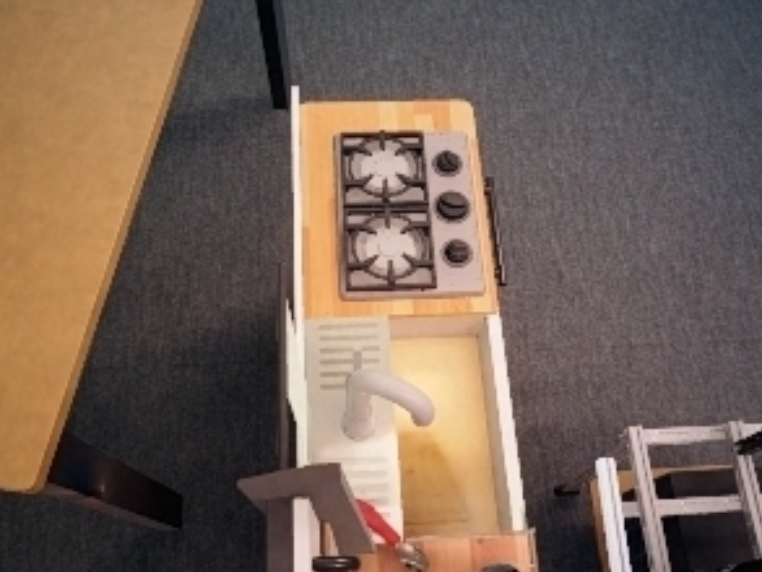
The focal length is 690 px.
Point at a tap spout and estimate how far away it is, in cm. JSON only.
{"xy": [417, 401], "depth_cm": 72.4}
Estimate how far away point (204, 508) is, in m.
1.394
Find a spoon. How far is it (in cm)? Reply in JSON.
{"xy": [412, 562], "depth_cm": 86.9}
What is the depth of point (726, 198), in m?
1.721
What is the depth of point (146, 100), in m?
0.870
